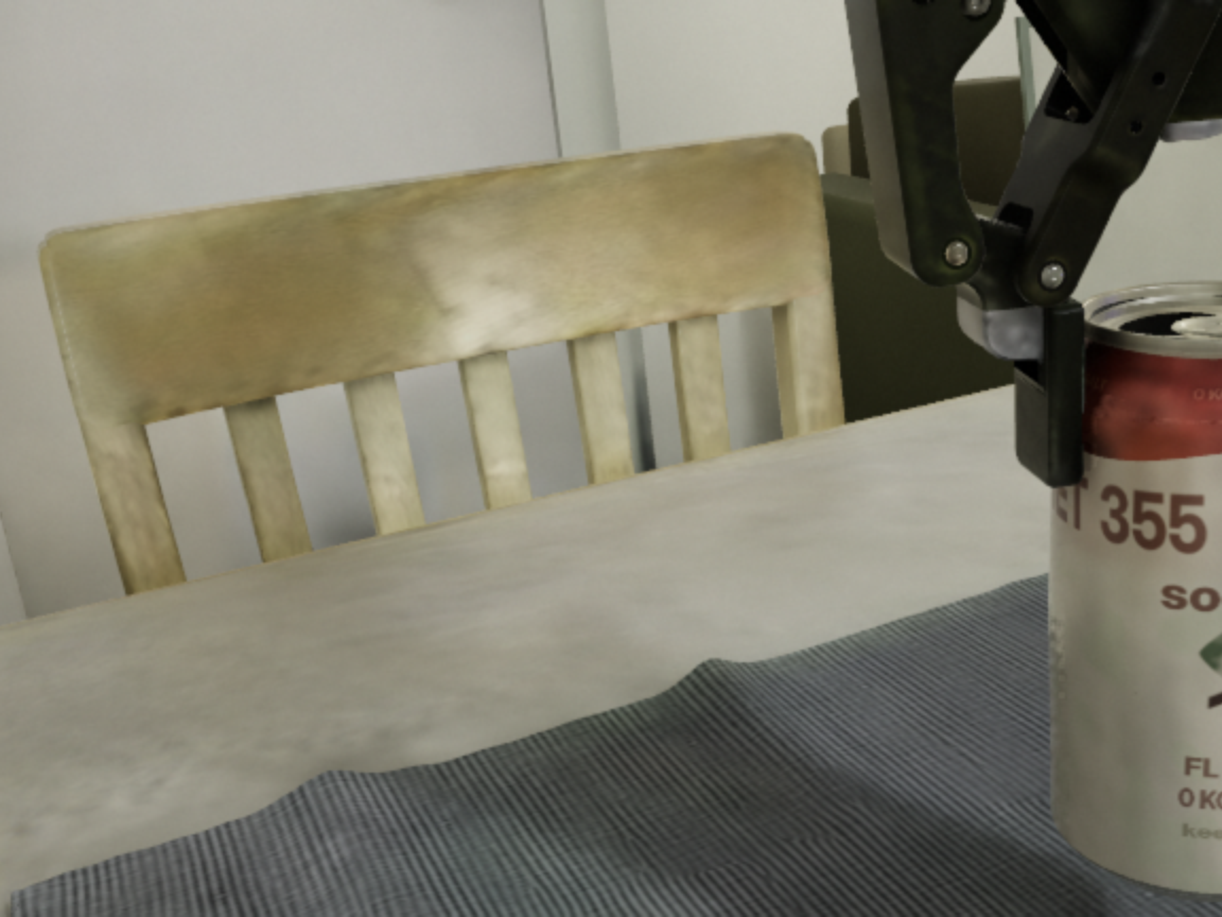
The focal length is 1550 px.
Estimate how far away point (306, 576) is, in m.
0.66
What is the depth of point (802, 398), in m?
0.91
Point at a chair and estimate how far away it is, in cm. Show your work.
Location: (168, 355)
Edge pixels: (76, 415), (827, 236)
Span in pixels = √((827 - 76)² + (415 - 236)²) = 772 px
Physical span ≈ 41.5 cm
Distance = focal length × physical span / span in pixels = 1550 × 41.5 / 772 = 83.3 cm
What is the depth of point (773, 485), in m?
0.73
